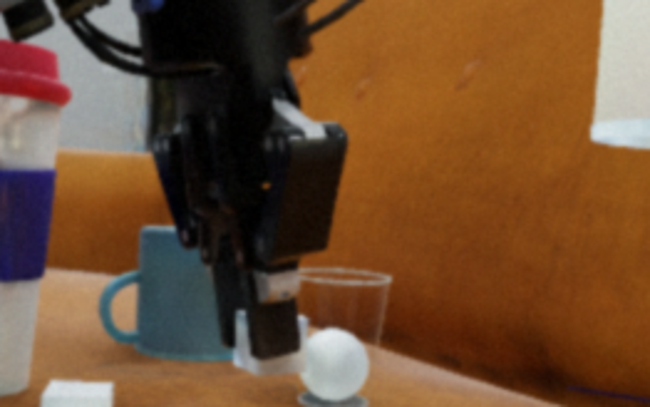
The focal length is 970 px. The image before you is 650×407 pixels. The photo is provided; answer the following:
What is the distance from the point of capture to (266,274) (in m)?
0.402

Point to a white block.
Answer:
(296, 366)

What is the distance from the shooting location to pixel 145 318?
2.060 feet

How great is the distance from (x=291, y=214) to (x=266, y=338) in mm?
65

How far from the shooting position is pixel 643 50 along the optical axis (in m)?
0.230

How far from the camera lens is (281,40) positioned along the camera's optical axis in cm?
39.1

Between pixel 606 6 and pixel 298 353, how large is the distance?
0.228m

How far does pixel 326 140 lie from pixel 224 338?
11.9 centimetres

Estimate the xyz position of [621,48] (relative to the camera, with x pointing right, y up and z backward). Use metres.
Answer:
(0.071, 0.038, -0.240)

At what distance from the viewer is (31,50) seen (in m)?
0.484

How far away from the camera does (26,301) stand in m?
0.497

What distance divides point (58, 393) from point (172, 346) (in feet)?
0.862

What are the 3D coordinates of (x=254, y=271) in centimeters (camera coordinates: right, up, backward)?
(-3.1, -2.9, -41.1)

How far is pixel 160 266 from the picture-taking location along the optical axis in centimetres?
61.9

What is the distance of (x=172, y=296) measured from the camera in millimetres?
616
